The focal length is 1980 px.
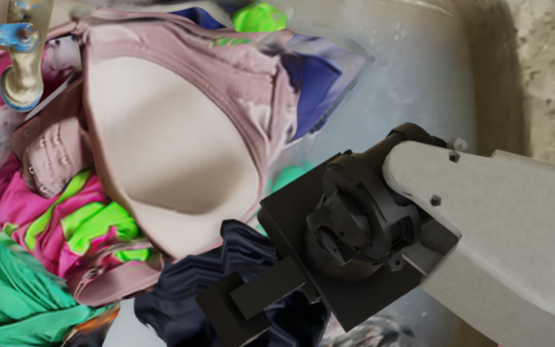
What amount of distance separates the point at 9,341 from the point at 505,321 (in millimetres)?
537

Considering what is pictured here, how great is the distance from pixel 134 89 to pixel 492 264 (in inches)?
21.86

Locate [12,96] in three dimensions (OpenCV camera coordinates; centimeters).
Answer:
(-17.9, -5.2, 134.0)

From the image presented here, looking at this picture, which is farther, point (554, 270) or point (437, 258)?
point (437, 258)

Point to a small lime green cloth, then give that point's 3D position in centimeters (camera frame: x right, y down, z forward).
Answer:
(258, 11), at (-1.6, -13.4, 164.5)

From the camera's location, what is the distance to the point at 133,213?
1.552 metres

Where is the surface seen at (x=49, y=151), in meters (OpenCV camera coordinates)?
(-0.182, -0.017, 1.582)

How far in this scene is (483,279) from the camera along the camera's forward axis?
3.749 ft

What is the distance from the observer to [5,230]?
5.215 feet

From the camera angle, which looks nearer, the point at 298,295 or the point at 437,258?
the point at 437,258

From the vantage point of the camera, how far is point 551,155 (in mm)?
1572

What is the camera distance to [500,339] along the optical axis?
3.936 ft

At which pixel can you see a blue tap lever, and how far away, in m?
(2,32), 1.299 m

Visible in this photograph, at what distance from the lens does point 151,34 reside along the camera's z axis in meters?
1.629

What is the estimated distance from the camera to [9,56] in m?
1.616

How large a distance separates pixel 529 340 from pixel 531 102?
1.413ft

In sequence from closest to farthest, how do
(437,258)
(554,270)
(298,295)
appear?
1. (554,270)
2. (437,258)
3. (298,295)

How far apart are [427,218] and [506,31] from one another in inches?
17.93

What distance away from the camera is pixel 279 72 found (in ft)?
5.280
